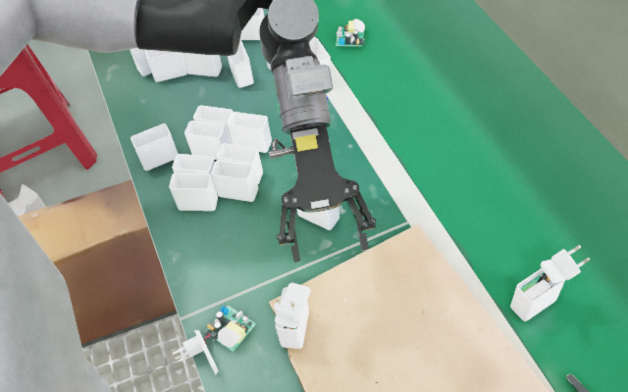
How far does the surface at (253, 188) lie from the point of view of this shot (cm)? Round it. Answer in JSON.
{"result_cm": 103}
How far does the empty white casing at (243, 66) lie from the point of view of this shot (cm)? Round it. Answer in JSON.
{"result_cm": 116}
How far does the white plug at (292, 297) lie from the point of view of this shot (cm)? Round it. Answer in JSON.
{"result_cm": 87}
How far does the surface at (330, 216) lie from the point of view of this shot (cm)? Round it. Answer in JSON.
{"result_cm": 97}
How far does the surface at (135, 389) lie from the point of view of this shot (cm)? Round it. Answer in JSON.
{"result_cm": 162}
